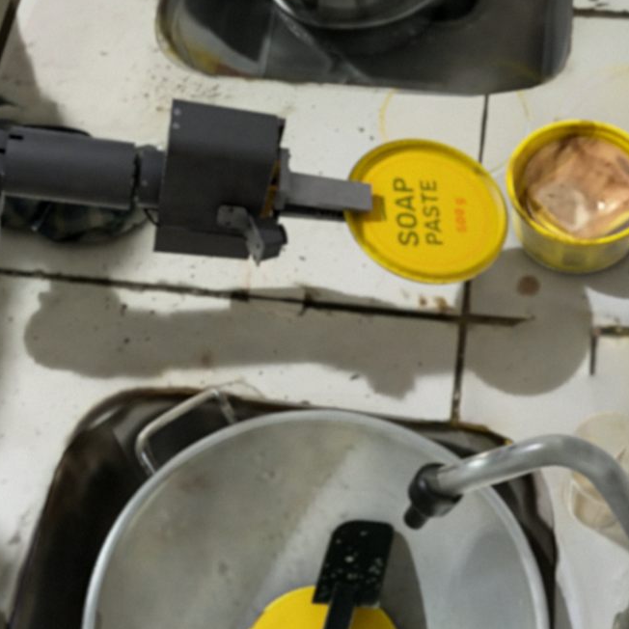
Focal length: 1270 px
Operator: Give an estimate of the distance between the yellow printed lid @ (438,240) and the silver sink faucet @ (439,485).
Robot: Around 12.8 in, point to point.
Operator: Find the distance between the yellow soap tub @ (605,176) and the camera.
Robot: Its depth is about 41.0 in.
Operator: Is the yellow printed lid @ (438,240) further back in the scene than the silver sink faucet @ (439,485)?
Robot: yep
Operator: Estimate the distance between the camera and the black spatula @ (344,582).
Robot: Estimated at 37.6 in.
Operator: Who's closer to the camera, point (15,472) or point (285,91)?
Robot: Point (15,472), I think.
